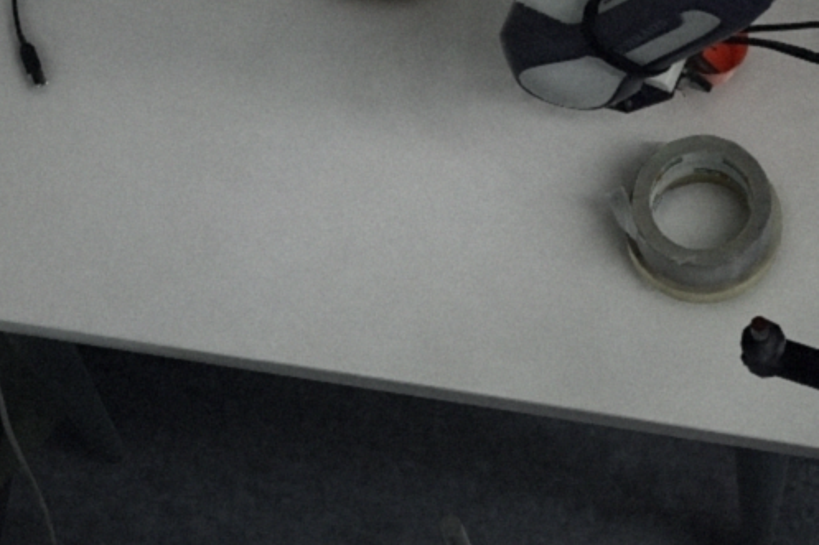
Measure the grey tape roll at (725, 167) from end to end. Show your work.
True size ≈ 11.0 cm
Opposite edges: (657, 151), (746, 271)
Apparent size = √((746 - 657)² + (271 - 151)²) = 149 px
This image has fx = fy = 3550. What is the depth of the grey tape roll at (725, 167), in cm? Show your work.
Depth = focal length × true size / apparent size = 3550 × 11.0 / 149 = 262.1 cm
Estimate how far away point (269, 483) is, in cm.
339.5
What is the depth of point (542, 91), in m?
2.36
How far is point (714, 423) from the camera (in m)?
2.61
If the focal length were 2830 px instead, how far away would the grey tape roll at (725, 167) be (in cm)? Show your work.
Depth = focal length × true size / apparent size = 2830 × 11.0 / 149 = 208.9 cm
